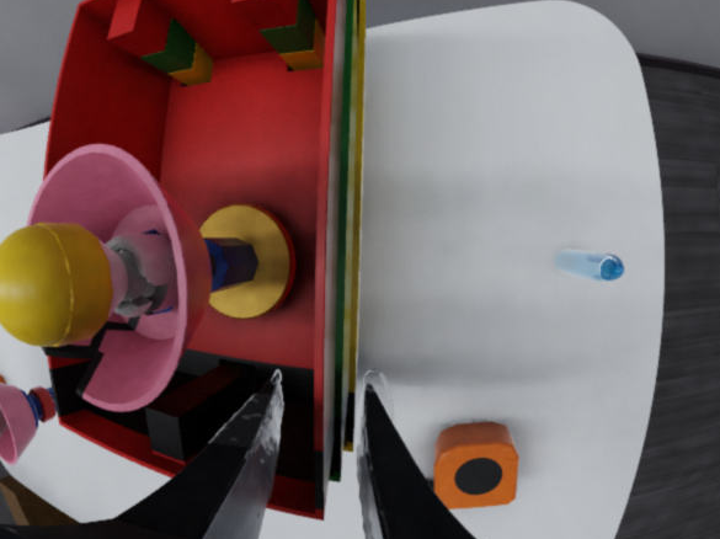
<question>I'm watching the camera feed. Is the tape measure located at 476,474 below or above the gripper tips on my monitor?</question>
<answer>below</answer>
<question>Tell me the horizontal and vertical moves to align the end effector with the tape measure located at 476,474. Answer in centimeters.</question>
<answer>right: 7.3, then down: 9.9</answer>
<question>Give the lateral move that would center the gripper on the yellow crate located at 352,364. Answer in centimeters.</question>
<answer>right: 0.8</answer>
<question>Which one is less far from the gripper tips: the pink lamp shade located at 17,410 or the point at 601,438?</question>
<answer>point at 601,438</answer>
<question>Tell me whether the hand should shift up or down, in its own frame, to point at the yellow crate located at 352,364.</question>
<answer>down</answer>
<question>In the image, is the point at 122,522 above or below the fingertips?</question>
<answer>below</answer>
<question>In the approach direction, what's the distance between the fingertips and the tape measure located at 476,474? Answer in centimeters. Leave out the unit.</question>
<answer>2.7</answer>
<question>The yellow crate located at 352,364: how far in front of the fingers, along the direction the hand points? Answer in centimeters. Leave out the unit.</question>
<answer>3.0</answer>
